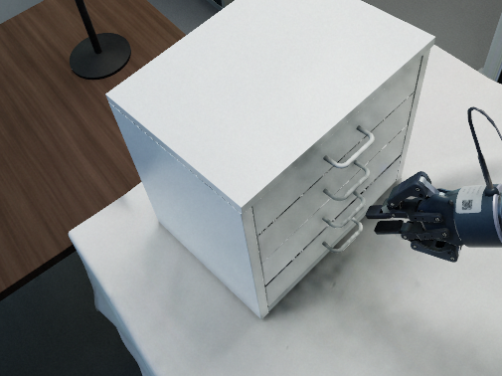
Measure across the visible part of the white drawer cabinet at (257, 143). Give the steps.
Physical size: about 48.4 cm
Edges: (162, 224), (404, 21)
Apparent size = sqrt((404 - 162)^2 + (224 - 21)^2) = 316 px
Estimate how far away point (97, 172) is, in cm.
118.2
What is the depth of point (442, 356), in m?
0.839
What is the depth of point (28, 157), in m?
1.237
